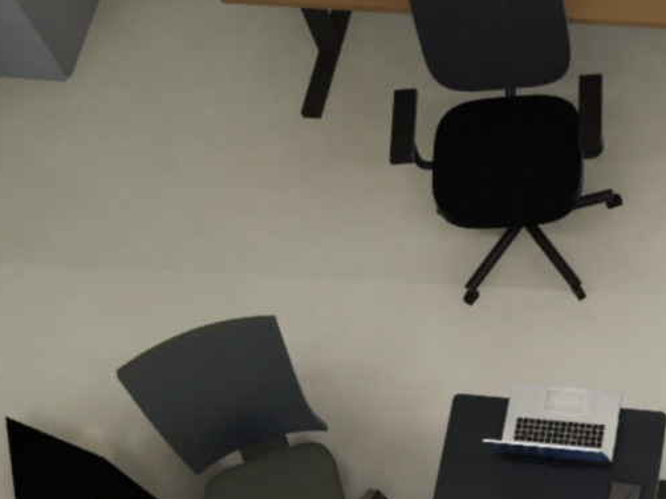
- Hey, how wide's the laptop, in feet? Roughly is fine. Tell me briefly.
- The estimated width of the laptop is 1 foot.
